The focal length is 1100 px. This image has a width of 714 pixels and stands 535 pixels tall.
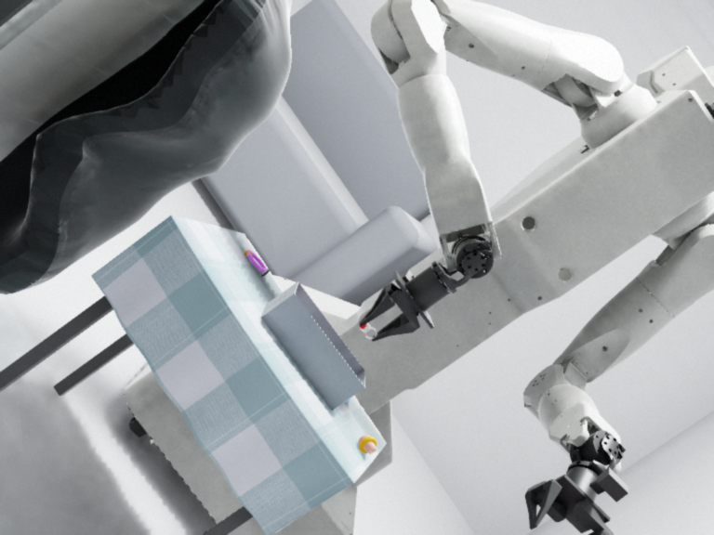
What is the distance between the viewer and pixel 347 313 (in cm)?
242.5

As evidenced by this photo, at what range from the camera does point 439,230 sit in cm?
182.2

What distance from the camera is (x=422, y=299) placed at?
5.989 feet

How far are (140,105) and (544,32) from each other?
3.480 feet

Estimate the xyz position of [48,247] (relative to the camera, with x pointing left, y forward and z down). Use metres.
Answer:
(0.356, 1.276, -0.023)

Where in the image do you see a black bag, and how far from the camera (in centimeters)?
(114, 123), 120.3 centimeters

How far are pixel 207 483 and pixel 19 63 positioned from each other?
1.092m

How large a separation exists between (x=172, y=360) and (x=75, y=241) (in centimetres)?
34.9

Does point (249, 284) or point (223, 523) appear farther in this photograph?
point (249, 284)

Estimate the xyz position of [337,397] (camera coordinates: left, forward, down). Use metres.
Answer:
(0.030, 1.721, 0.204)

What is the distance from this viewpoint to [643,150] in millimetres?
2050

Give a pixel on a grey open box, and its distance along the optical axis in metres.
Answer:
(303, 342), 1.706 metres

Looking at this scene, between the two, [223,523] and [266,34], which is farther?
[223,523]

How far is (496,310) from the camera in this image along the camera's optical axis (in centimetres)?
216.4

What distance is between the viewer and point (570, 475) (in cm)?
177.0

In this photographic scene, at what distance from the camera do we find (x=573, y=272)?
208.9 cm

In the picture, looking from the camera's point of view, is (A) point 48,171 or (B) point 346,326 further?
(B) point 346,326

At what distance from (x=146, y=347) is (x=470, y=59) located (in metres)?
0.840

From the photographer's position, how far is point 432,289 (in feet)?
5.977
